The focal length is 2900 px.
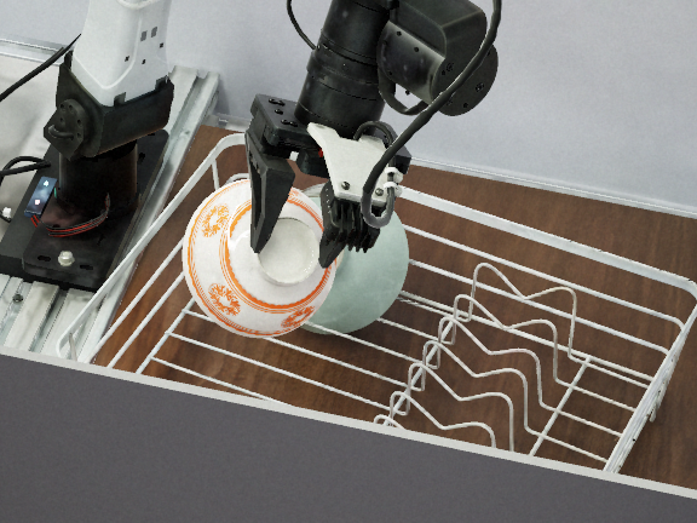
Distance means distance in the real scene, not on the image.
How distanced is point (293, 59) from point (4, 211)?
324 mm

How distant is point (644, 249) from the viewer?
7.851 feet

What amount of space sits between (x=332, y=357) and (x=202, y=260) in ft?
0.887

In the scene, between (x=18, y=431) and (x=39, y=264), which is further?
(x=39, y=264)

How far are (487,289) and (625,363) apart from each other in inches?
5.02

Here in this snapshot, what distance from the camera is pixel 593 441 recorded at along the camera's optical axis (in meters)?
2.213

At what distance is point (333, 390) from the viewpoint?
2.196 m

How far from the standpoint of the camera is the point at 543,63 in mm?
2457

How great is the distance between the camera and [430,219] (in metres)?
2.405

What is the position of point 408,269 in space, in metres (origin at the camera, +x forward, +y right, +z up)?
(2.354, 0.049, -0.006)

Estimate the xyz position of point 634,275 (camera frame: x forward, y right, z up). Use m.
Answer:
(2.367, 0.234, -0.011)

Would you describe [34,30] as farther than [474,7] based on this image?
Yes

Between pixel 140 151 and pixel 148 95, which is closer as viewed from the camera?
pixel 148 95

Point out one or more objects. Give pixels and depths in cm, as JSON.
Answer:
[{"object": "white wire dish rack", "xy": [616, 460], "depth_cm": 208.2}]

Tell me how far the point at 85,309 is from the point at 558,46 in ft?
1.777

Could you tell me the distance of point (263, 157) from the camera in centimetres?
195.2

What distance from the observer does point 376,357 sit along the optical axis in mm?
2269

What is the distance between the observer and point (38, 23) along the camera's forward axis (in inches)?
100.39
